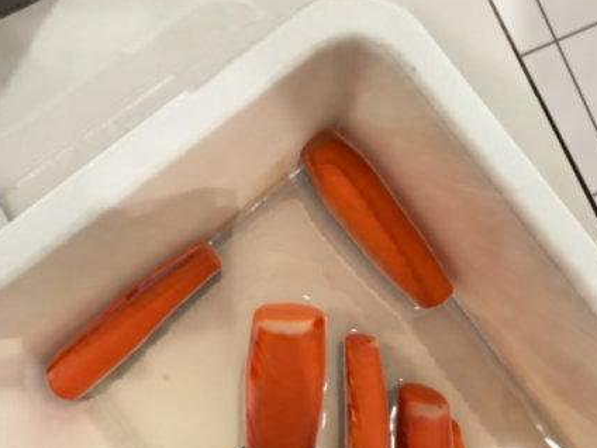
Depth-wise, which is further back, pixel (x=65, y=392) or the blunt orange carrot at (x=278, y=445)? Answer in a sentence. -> Of pixel (x=65, y=392) and the blunt orange carrot at (x=278, y=445), the more distant from the viewpoint is pixel (x=65, y=392).
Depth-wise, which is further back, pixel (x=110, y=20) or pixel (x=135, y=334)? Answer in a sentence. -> Of pixel (x=110, y=20) and pixel (x=135, y=334), the more distant from the viewpoint is pixel (x=110, y=20).
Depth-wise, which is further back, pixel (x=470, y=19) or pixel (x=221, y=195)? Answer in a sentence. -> Of pixel (x=470, y=19) and pixel (x=221, y=195), the more distant from the viewpoint is pixel (x=470, y=19).
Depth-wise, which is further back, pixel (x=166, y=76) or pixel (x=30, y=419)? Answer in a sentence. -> Of pixel (x=166, y=76) and pixel (x=30, y=419), the more distant from the viewpoint is pixel (x=166, y=76).
